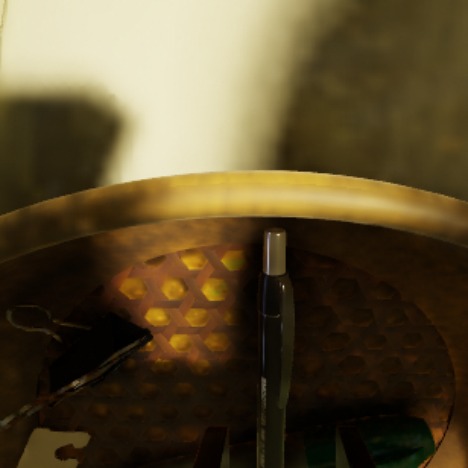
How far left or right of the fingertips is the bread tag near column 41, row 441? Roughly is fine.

left by 10 centimeters

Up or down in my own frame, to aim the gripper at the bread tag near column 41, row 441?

down

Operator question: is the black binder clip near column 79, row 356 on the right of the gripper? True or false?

false

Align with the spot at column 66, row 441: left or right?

left

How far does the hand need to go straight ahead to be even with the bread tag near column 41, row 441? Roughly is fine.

3 centimeters

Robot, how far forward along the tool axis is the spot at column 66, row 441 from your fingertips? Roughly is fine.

4 centimeters

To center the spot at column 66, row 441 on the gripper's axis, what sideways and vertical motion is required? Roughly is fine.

left by 9 centimeters / down by 2 centimeters

